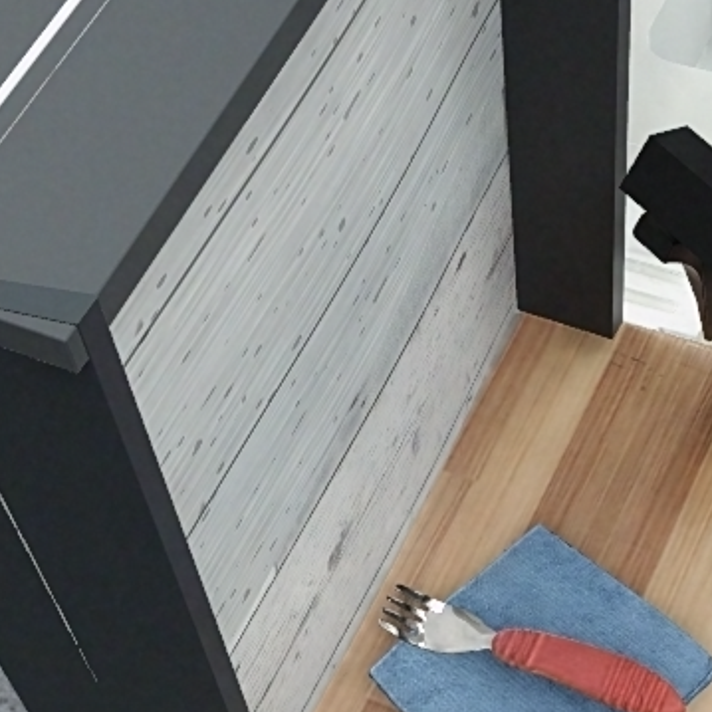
[request] In this picture, how far from the camera is the fork near (643,697)? Round it. Write numbers in words.
[reply] seventy-two centimetres
[request] how far is the point at (532,510) from the fork near (643,697) in real life
Round it. Write numbers in words.
[reply] twelve centimetres
[request] From the point at (703,663), how far is the point at (528,552)? Round it. Write numbers in words.
[reply] nine centimetres
[request] The point at (506,558) closer than 60 centimetres to the lens? Return a boolean.
[reply] false
